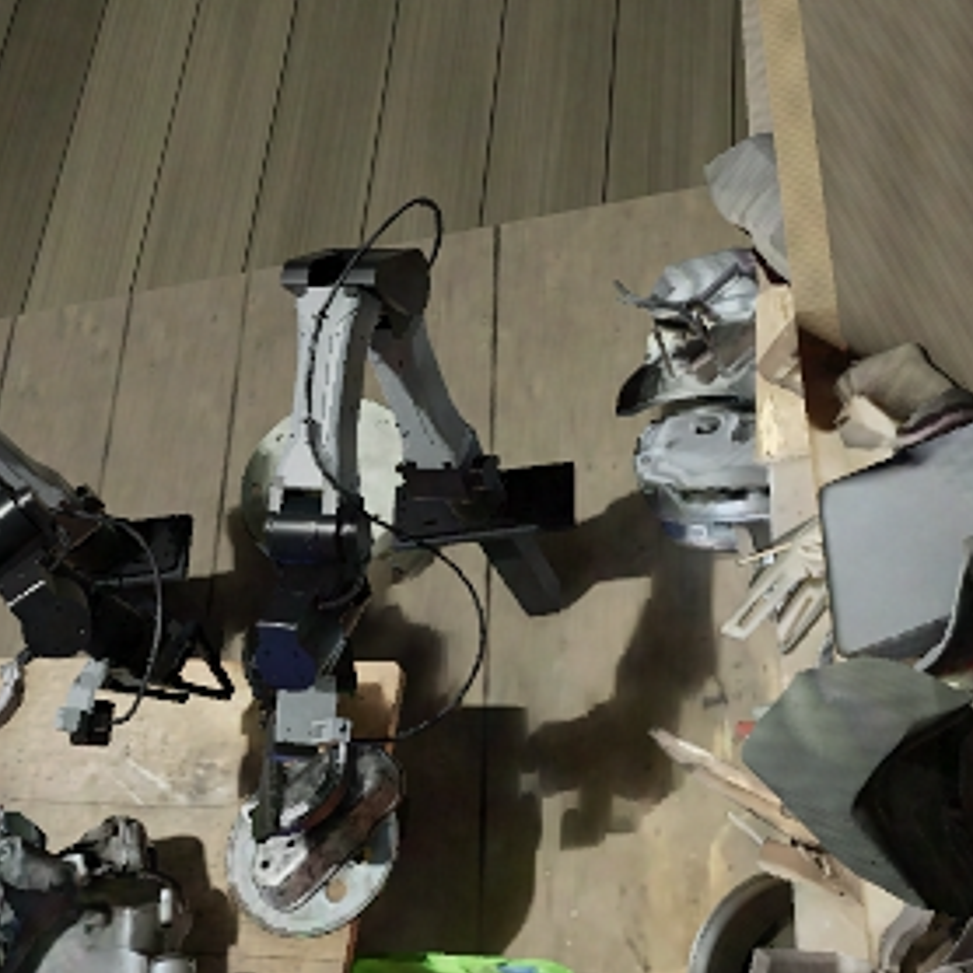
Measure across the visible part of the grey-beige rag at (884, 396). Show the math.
Real size ≈ 10.5 cm
Opposite edges: (840, 439), (930, 353)
Size in pixels = √((930 − 840)² + (439 − 353)²) = 124 px
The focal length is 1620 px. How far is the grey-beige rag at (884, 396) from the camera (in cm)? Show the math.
Distance = focal length × real size / size in pixels = 1620 × 10.5 / 124 = 137.2 cm
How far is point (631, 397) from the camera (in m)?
1.840
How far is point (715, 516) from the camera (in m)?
1.871
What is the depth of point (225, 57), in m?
2.691
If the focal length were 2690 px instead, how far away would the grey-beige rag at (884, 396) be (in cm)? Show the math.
Distance = focal length × real size / size in pixels = 2690 × 10.5 / 124 = 227.8 cm
